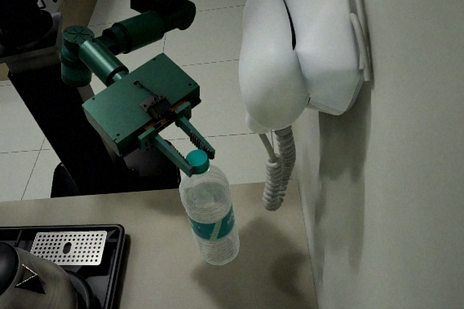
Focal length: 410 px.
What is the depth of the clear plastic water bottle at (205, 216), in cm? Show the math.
True span ≈ 7.1 cm
Opposite edges: (190, 222), (233, 208)
Span in the image = sqrt((233 - 190)^2 + (222 - 208)^2) = 45 px
Depth = focal length * true span / span in the image = 410 * 7.1 / 45 = 64.7 cm
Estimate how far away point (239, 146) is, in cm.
198.4
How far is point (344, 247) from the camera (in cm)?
42.0
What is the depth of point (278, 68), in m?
0.302
